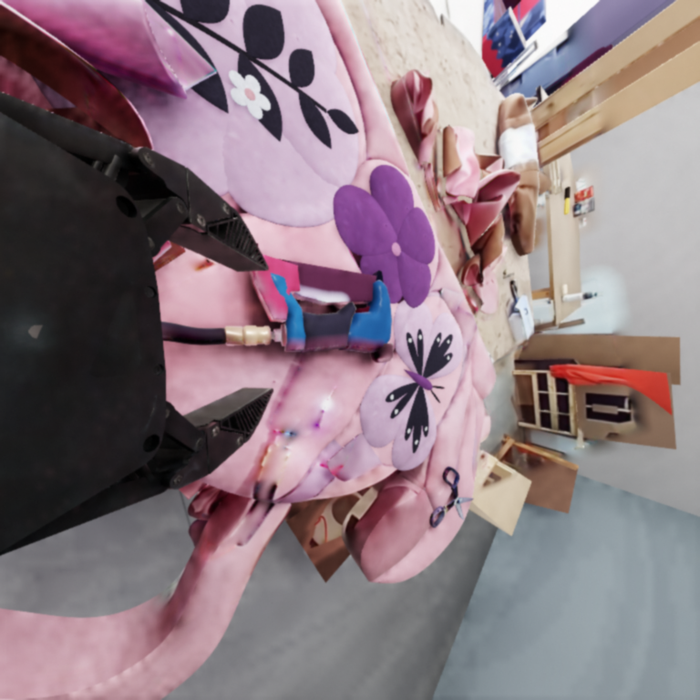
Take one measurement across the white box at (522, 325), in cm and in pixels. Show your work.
Real span ≈ 21.8 cm
Edge pixels: (518, 299), (525, 344)
Span in pixels = √((525 − 518)² + (344 − 299)²) = 46 px
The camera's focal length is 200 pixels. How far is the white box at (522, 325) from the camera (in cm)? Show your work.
Depth = focal length × real span ÷ span in pixels = 200 × 21.8 ÷ 46 = 94.8 cm
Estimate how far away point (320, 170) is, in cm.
30.3
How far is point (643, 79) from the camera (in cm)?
70.1
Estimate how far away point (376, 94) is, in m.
0.35
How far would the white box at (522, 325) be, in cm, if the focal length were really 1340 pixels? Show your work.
Depth = focal length × real span ÷ span in pixels = 1340 × 21.8 ÷ 46 = 635.0 cm
